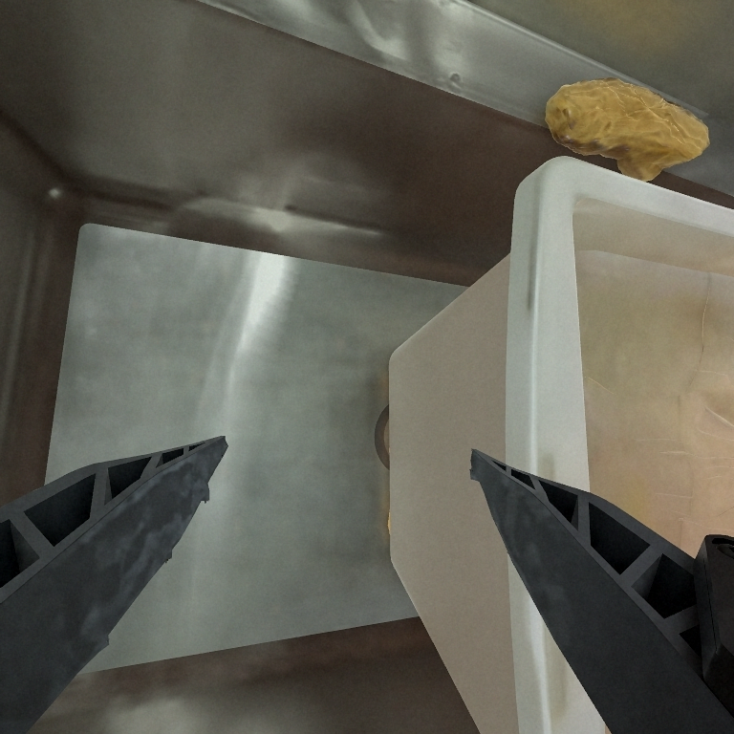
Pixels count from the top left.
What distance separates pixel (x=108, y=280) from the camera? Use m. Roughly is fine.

0.37

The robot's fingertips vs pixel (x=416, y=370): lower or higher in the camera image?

lower

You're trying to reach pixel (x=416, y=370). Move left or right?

right

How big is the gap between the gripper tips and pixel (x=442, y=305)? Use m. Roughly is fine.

0.41

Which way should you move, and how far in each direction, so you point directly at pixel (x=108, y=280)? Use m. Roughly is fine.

0.26 left and 0.07 up

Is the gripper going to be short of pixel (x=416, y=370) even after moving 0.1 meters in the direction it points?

yes

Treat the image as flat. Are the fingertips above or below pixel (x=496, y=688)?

above

